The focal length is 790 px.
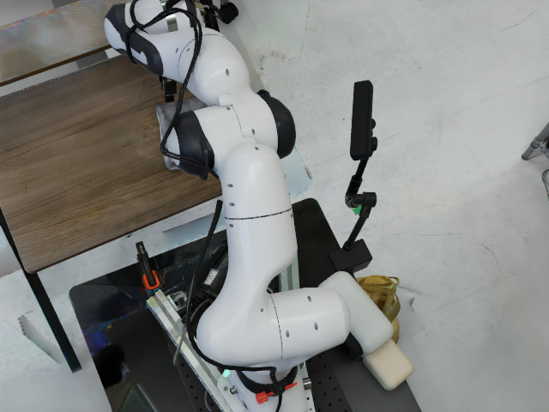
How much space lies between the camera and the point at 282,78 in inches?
110.59

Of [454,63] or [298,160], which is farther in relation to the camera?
[454,63]

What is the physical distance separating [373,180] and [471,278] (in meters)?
0.46

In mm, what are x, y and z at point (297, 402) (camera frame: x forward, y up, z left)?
(1508, -376, -43)

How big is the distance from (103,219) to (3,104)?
15.36 inches

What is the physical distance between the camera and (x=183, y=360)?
166.2 centimetres

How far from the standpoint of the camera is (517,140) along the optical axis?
278.6 cm

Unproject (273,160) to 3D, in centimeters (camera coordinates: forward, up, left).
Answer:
(123.3, 7.0, 0.2)

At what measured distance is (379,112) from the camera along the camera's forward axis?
2.79m

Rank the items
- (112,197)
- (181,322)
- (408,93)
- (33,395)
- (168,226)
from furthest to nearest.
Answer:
(408,93) → (168,226) → (33,395) → (112,197) → (181,322)

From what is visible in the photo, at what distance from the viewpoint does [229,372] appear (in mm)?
1515

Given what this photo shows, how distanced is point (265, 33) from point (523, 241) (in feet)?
3.83

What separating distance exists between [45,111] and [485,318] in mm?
1491

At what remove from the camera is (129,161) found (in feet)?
6.08

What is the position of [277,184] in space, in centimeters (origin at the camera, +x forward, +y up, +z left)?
(123.1, 3.4, -0.5)

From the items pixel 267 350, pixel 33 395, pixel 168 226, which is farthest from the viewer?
pixel 168 226

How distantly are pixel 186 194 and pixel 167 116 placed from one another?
0.661ft

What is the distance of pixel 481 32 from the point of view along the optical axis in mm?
2960

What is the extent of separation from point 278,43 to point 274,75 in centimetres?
13.7

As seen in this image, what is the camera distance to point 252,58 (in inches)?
111.48

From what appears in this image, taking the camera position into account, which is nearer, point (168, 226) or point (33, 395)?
point (33, 395)

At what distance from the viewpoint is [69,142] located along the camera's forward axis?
186.0 cm
